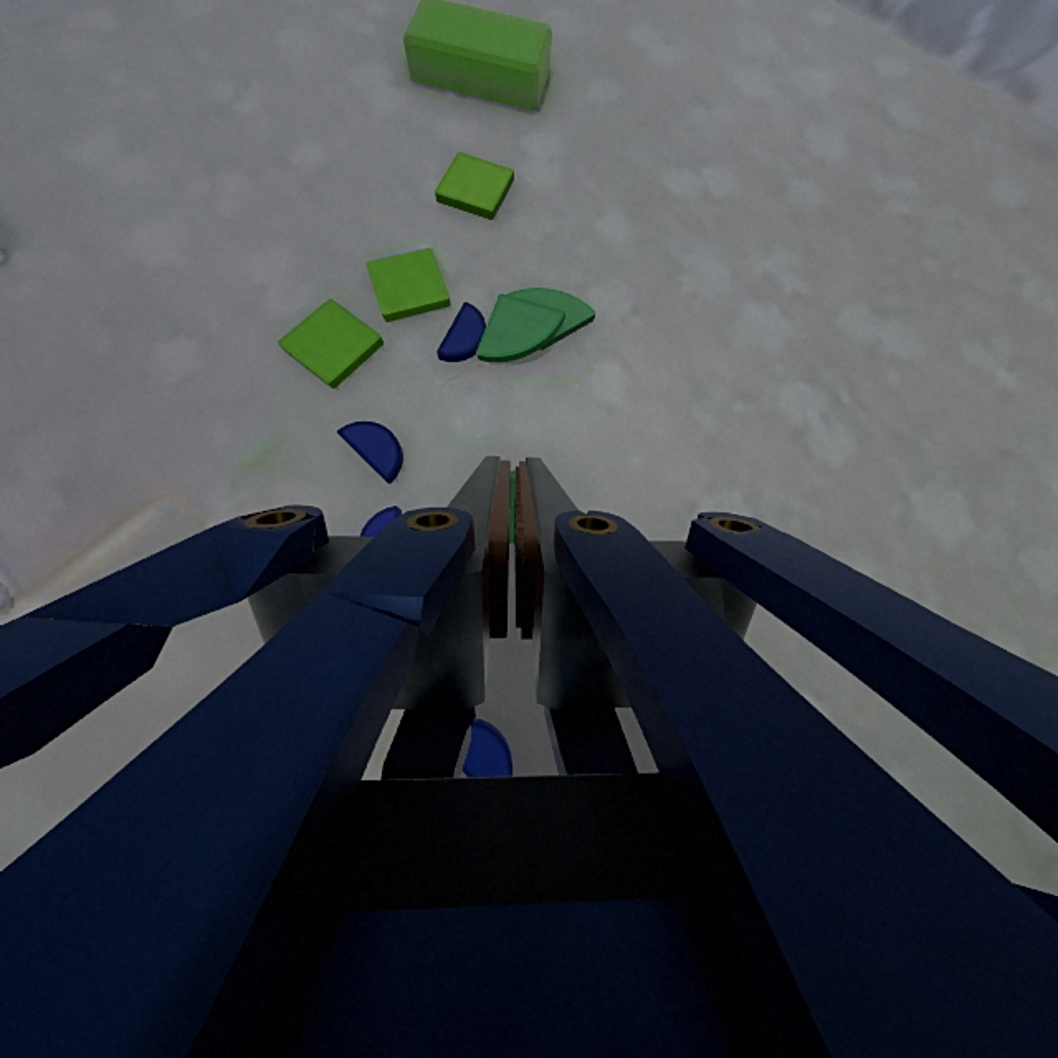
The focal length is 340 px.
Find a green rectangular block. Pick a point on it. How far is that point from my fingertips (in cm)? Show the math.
Where the fingertips would meet: at (511, 492), depth ≈ 10.1 cm
Green rectangular block: at (467, 53), depth ≈ 14.5 cm
Ahead = object depth − fingertip depth = 14.5 − 10.1 = 4.4 cm
Right of the fingertips ≈ -2.2 cm
Down from the fingertips ≈ -19.5 cm
Distance = √(ahead² + right² + down²) = √(4.4² + (-2.2)² + (-19.5)²) = 20.1 cm
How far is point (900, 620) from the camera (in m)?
0.026
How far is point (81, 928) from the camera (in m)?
0.010
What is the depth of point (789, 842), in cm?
1.3
